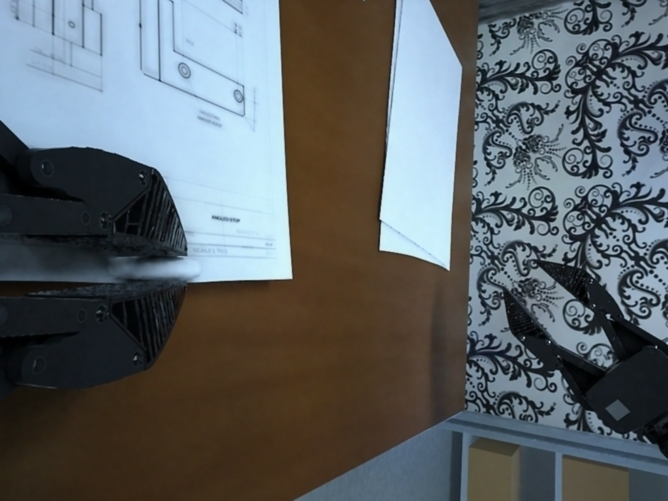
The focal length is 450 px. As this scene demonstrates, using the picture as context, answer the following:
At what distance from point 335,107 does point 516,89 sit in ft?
1.744

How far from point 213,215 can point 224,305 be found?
58 millimetres

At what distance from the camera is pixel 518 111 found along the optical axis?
2.492ft

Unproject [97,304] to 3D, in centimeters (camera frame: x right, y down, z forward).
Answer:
(-6.5, 1.5, 12.3)

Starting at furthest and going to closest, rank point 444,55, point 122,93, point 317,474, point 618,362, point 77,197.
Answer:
point 444,55, point 618,362, point 317,474, point 122,93, point 77,197

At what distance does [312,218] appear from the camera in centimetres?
33.8

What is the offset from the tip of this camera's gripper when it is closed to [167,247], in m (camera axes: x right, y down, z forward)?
(0.008, -0.009, -0.033)

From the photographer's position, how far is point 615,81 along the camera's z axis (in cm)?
69.0

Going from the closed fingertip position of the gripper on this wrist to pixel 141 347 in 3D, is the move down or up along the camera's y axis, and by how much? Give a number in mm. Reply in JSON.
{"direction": "down", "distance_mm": 23}

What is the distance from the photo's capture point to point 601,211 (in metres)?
0.674

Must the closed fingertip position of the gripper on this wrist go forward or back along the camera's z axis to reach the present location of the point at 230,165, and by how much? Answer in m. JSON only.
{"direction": "forward", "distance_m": 0.048}

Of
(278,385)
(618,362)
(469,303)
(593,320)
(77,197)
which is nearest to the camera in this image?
(77,197)

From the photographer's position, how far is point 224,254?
0.235m

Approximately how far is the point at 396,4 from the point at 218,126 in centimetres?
32.4

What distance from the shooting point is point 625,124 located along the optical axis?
26.55 inches

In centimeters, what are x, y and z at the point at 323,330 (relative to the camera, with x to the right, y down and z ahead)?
(-0.8, 6.2, 34.9)

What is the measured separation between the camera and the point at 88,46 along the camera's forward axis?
182mm

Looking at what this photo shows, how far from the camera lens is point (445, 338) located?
60.0 centimetres

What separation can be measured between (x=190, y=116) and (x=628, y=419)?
1.449ft

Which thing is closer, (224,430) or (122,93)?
(122,93)

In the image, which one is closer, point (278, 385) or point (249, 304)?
point (249, 304)

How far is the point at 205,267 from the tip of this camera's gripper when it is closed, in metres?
0.024

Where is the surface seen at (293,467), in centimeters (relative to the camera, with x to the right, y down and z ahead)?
(-2.9, 15.3, 31.6)

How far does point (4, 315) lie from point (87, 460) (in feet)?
0.435

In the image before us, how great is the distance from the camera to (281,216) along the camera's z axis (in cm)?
27.9

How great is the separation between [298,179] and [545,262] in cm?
29.6
